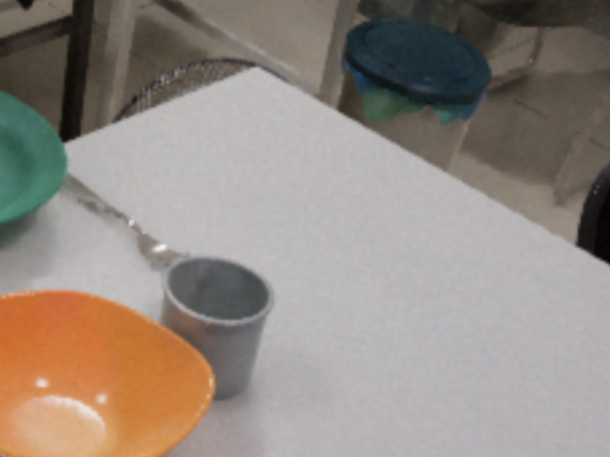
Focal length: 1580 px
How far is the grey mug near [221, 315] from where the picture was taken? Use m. around 1.29 meters
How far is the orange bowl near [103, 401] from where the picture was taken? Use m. around 1.20 meters
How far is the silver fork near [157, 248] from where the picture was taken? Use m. around 1.39 meters
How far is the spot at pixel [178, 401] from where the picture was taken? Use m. around 1.17 meters
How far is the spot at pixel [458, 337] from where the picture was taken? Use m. around 1.38 meters
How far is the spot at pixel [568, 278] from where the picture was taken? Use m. around 1.50 meters
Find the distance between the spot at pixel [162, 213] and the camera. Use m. around 1.44 meters
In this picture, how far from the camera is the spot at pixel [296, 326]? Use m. around 1.34 meters
